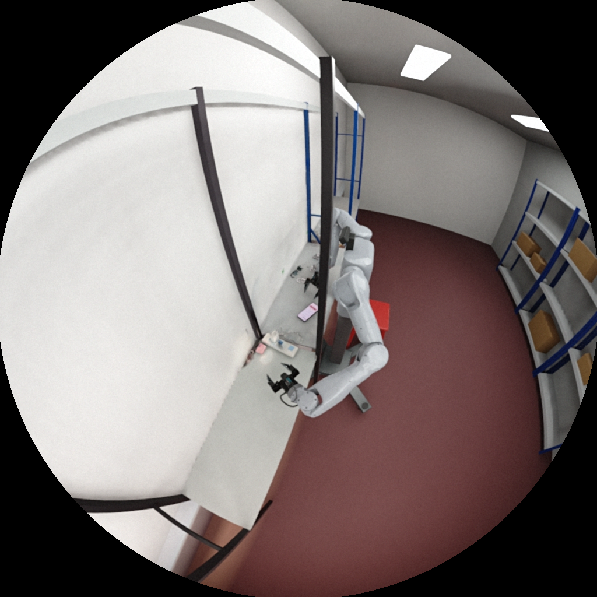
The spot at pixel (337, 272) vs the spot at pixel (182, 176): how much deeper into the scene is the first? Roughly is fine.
1.2 meters
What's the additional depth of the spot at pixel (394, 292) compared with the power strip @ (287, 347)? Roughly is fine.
1.3 meters
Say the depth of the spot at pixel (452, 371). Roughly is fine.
1.7 meters
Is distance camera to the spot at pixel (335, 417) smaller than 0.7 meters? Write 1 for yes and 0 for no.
0
